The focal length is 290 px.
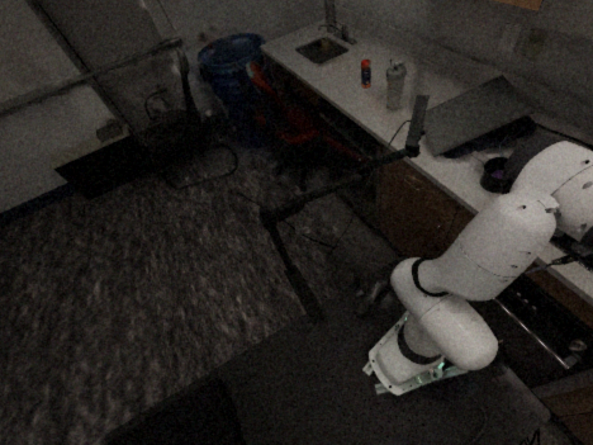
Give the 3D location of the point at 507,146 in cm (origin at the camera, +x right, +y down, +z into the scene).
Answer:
(87.9, -31.4, 117.7)

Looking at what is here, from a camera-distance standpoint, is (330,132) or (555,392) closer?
(555,392)

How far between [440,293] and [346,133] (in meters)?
1.249

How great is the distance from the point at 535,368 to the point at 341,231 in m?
1.291

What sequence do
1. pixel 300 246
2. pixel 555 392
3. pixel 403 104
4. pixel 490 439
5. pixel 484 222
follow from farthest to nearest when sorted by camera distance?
pixel 300 246 > pixel 403 104 > pixel 555 392 > pixel 490 439 > pixel 484 222

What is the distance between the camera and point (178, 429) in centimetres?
86.2

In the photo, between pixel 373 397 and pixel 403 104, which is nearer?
pixel 373 397

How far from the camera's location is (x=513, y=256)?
1.403 ft

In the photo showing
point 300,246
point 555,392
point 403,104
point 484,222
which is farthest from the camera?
point 300,246

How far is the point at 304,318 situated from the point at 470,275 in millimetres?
687

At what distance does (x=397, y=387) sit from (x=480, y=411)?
234 millimetres

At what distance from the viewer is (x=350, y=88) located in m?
1.661

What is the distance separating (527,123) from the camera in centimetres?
112.8

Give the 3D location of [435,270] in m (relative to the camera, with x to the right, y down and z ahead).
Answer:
(0.272, 0.093, 0.559)

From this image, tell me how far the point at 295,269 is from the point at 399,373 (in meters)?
0.525

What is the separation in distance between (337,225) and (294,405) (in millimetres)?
1429

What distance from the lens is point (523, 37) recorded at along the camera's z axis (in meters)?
1.186

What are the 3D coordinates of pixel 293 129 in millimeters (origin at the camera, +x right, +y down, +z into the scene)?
(-8, -666, 2113)

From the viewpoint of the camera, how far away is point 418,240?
61.17 inches

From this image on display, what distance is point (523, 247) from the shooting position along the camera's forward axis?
1.366 ft

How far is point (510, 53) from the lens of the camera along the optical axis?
126.3 centimetres

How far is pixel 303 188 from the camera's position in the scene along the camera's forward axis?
2.423 meters
